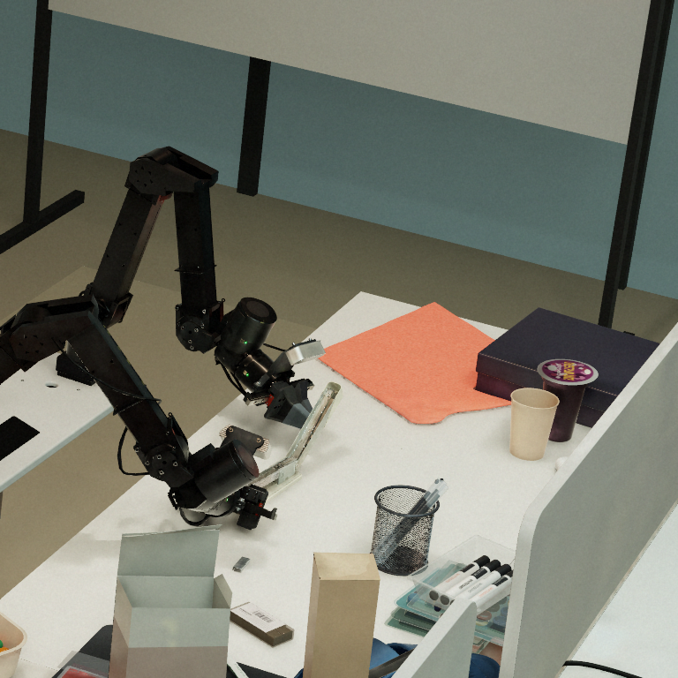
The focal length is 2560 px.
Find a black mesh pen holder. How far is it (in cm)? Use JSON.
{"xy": [395, 566], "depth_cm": 356.7}
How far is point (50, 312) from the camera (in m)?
3.47
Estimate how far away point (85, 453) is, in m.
5.47
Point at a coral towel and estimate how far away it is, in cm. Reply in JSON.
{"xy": [387, 360], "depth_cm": 422.5}
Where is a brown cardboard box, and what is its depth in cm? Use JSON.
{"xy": [348, 593], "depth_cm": 295.4}
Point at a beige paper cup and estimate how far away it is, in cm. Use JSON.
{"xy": [537, 411], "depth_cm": 390.8}
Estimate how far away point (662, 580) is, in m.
3.65
